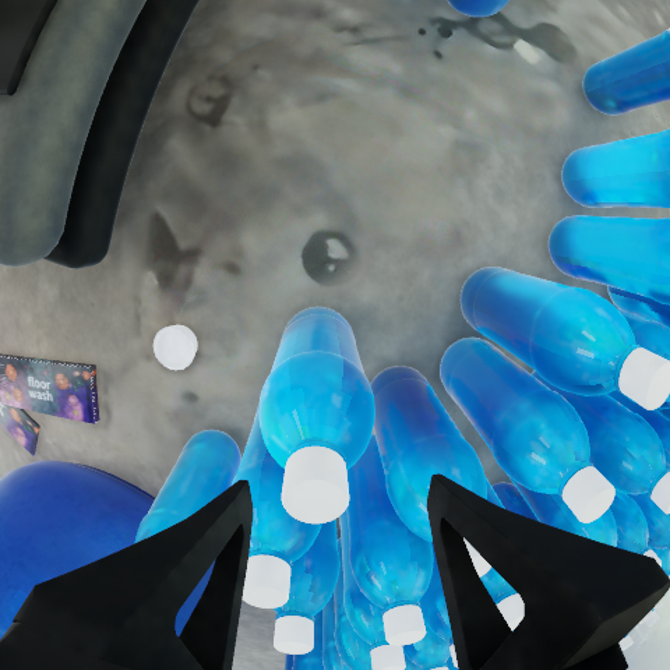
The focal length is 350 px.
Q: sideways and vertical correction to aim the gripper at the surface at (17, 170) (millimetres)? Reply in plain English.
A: Go 225 mm to the left and 144 mm up.
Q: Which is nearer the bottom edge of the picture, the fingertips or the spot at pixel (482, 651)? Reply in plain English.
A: The spot at pixel (482, 651) is nearer the bottom of the picture than the fingertips.
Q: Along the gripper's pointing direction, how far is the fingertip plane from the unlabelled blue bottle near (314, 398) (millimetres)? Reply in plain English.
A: Close to 82 mm.
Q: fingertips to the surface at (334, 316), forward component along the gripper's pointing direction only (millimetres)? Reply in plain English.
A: About 245 mm, forward only.
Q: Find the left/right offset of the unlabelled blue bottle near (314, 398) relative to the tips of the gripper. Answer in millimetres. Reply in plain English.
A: Roughly 10 mm to the left.
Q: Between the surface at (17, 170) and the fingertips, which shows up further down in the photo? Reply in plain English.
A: The fingertips are further down in the photo.
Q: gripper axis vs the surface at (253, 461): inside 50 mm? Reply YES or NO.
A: NO.
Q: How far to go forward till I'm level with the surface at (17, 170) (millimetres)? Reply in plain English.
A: Roughly 106 mm.
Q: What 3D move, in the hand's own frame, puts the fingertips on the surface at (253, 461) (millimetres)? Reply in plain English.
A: The hand-frame displacement from the fingertips to the surface at (253, 461) is 59 mm to the left, 88 mm down and 133 mm forward.
